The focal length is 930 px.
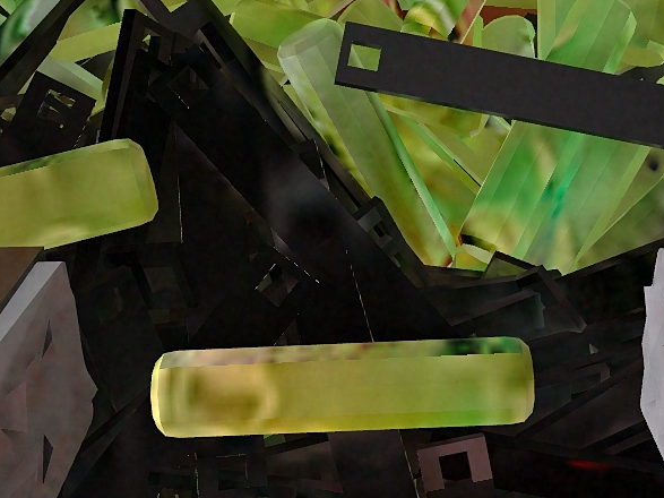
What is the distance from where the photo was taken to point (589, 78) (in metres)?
0.113

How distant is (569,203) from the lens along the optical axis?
120 mm

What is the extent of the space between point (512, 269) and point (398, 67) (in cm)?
2.8

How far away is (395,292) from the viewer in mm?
104

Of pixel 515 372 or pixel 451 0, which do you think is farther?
pixel 451 0

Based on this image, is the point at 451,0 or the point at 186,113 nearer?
the point at 186,113

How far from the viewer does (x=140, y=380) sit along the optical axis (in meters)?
0.105

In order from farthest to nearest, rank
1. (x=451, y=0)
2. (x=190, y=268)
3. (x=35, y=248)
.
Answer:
1. (x=451, y=0)
2. (x=190, y=268)
3. (x=35, y=248)

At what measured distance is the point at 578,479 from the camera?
0.345ft

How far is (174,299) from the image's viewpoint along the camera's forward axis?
103 millimetres

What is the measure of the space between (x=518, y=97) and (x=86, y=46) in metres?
0.067

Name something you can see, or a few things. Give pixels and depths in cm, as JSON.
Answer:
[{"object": "strip", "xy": [458, 80], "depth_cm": 11.3}, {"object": "translucent yellow-green bar", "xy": [378, 369], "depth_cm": 9.1}]

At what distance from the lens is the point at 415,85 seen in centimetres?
11.3

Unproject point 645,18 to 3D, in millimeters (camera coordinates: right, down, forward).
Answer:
(43, -31, 126)

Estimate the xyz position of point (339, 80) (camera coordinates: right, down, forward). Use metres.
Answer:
(0.001, -0.020, 0.113)

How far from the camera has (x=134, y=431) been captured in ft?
0.335
